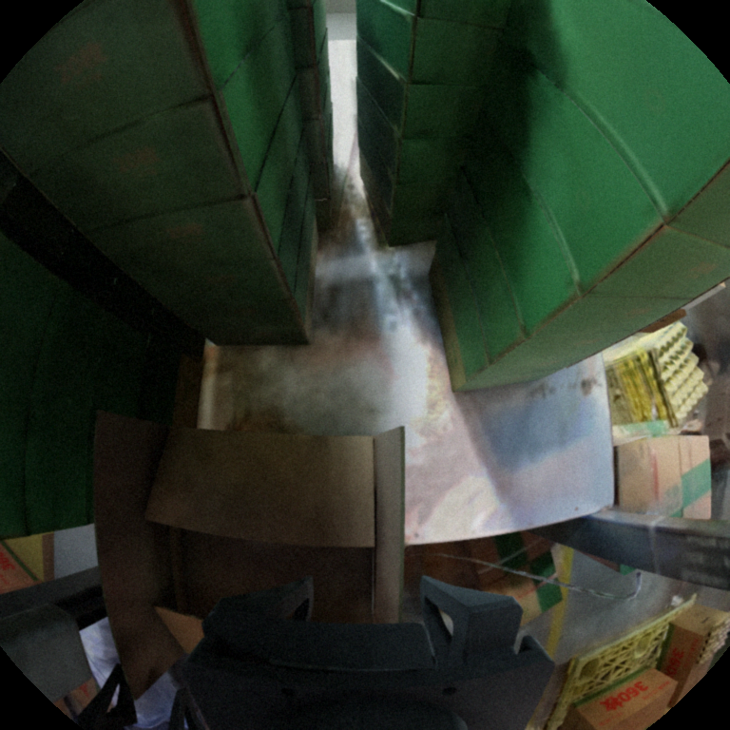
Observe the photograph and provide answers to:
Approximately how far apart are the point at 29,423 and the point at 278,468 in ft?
0.77

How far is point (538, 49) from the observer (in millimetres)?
128

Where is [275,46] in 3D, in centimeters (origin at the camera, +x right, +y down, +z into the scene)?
(-8.1, -28.8, 17.4)

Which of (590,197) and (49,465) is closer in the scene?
(590,197)

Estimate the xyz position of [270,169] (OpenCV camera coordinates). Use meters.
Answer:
(-0.082, -0.169, 0.230)

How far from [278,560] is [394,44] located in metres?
0.56

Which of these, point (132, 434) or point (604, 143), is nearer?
point (604, 143)

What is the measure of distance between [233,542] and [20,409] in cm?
22.6

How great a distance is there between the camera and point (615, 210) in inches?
5.06

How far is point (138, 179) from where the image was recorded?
0.16 meters

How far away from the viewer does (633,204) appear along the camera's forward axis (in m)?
0.11

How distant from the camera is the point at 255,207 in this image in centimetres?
21.9

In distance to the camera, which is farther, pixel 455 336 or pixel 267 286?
pixel 455 336

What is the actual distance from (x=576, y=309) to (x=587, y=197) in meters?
0.09

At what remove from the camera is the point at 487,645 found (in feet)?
0.24

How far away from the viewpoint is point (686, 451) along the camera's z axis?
0.49 meters

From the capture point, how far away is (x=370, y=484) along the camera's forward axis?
21.9cm

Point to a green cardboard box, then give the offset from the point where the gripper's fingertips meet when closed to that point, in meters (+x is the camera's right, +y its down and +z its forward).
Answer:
(527,256), offset (0.141, -0.217, 0.097)
